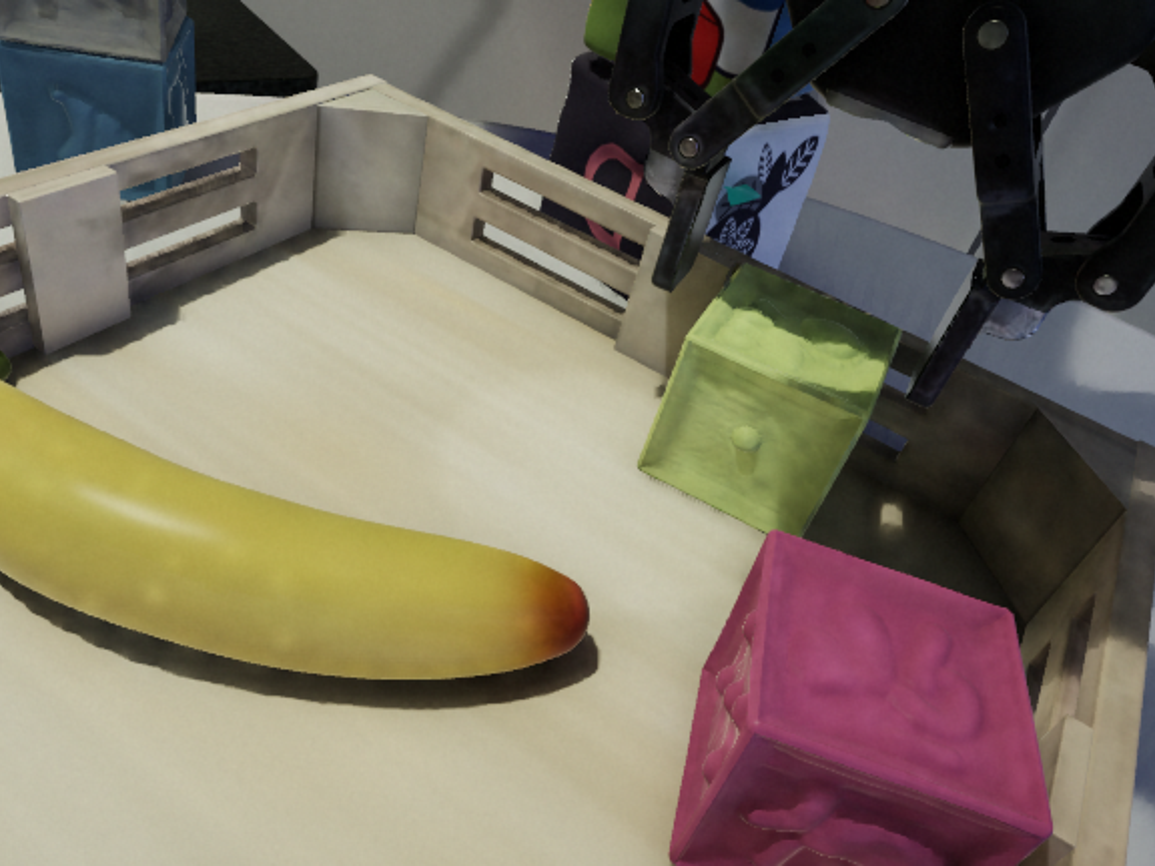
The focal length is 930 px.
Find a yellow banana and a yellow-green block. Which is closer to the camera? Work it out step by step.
Yellow banana: pixel (1, 466), depth ~ 19.1 cm
Yellow-green block: pixel (811, 379), depth ~ 25.6 cm
Compare the depths: 19.1 < 25.6
Closer: yellow banana
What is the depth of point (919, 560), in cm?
28.5
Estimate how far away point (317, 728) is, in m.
0.202
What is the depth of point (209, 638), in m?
0.193
